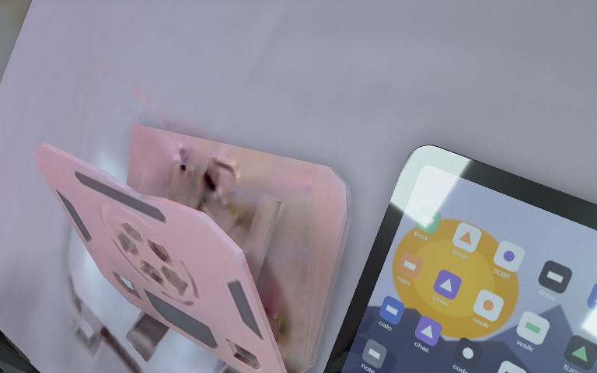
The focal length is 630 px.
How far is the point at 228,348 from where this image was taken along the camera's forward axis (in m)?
0.318

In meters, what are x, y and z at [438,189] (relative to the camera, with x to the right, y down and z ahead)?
(0.062, 0.001, 0.280)

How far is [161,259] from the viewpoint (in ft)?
0.979

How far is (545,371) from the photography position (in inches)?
9.72

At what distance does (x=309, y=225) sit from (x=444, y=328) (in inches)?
3.36

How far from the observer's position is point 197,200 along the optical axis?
36.7 centimetres

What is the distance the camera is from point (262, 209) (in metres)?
0.332

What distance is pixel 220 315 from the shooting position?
295 millimetres

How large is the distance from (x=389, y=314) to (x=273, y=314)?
0.069m

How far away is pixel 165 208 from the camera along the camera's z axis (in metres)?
0.256

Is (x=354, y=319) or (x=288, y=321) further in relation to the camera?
(x=288, y=321)

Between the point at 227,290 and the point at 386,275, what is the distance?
0.244 feet

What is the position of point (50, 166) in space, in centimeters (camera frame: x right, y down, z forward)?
(-12.5, -1.0, 31.7)

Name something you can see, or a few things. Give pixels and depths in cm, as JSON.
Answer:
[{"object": "pink tablet stand", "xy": [214, 228], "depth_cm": 24.0}]

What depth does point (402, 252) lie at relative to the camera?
287 millimetres

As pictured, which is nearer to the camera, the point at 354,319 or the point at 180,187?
the point at 354,319

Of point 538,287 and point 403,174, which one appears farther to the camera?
point 403,174

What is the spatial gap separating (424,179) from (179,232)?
0.364ft
